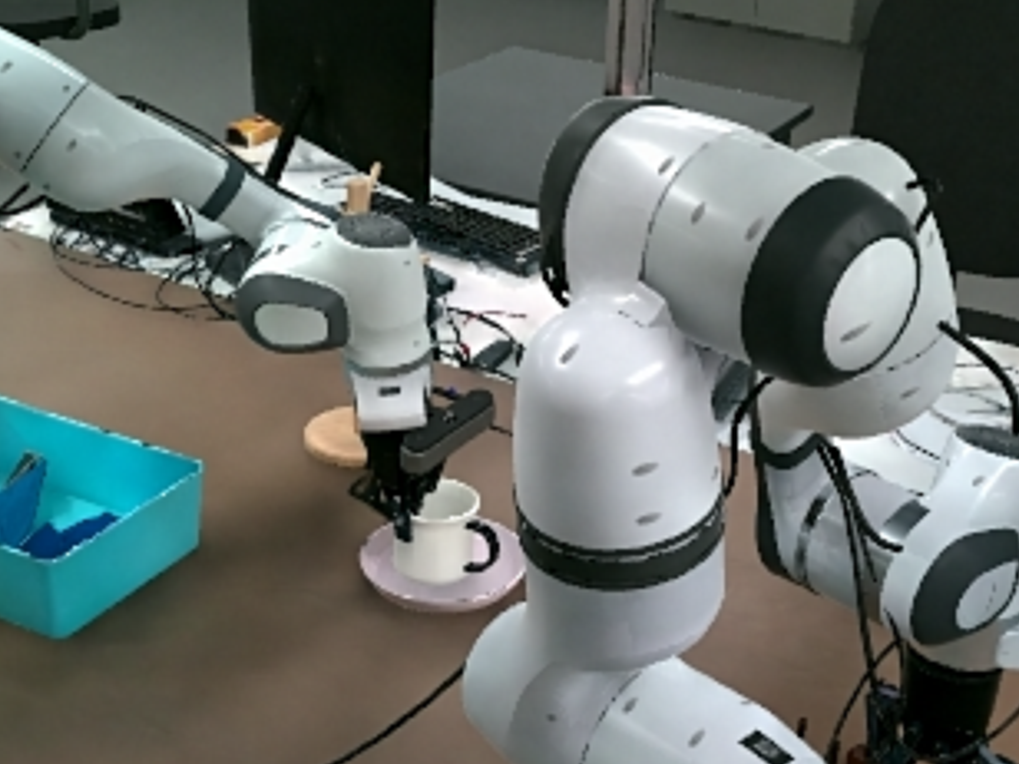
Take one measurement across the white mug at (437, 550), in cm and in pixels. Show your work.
Physical size ≈ 10.1 cm
Endpoints: (410, 578), (475, 513)
Size in pixels = sqrt((475 - 410)^2 + (578 - 513)^2) = 92 px
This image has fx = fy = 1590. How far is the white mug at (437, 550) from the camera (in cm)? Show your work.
Depth = focal length * physical size / size in pixels = 1590 * 10.1 / 92 = 174.6 cm
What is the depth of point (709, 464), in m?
0.81
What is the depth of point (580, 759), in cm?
92.7
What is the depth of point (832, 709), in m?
1.59
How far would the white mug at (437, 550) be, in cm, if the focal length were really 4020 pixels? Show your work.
Depth = focal length * physical size / size in pixels = 4020 * 10.1 / 92 = 441.3 cm
